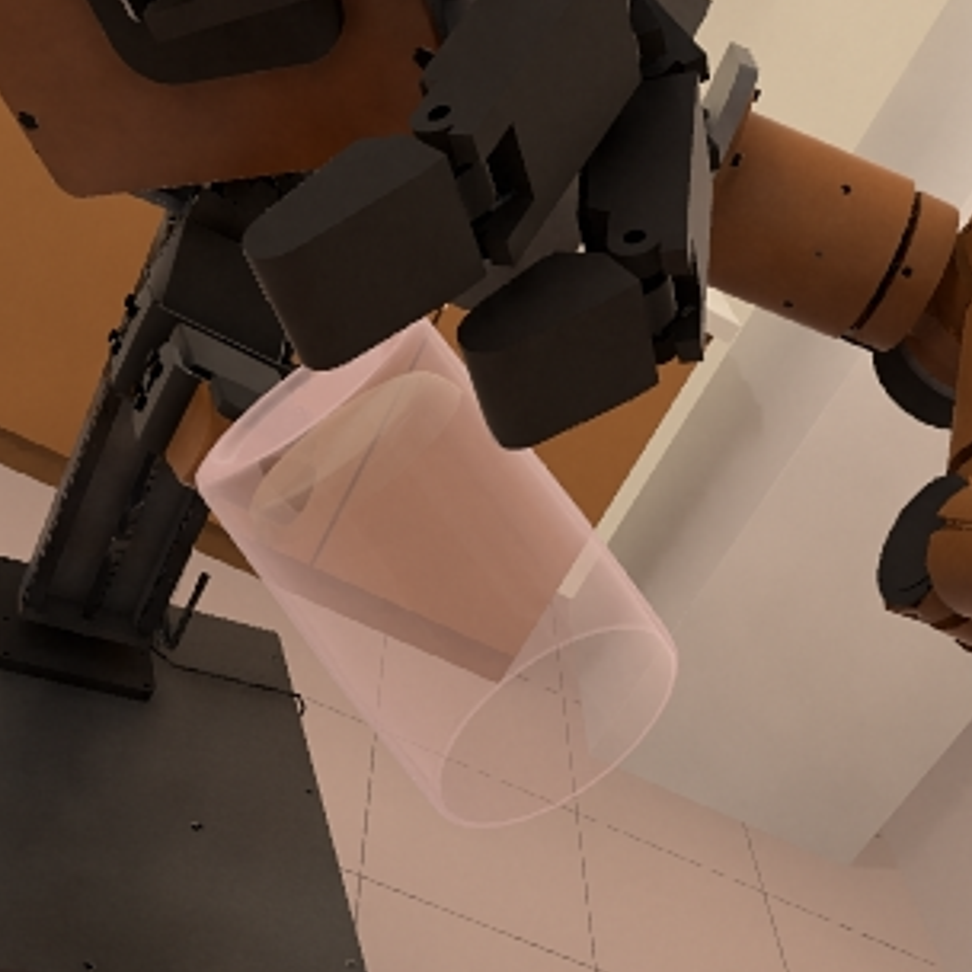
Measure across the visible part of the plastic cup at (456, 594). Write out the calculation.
True span ≈ 9.8 cm
Endpoints: (291, 374), (595, 779)
Span in pixels = √((595 - 291)² + (779 - 374)²) = 506 px
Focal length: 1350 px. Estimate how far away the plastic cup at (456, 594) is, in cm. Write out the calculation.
Distance from the camera = focal length × true span / span in pixels = 1350 × 9.8 / 506 = 26.1 cm
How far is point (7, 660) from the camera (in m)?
1.357
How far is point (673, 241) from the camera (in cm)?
22.3
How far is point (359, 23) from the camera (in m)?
0.290
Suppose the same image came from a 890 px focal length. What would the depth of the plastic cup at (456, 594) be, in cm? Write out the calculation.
Distance from the camera = focal length × true span / span in pixels = 890 × 9.8 / 506 = 17.2 cm
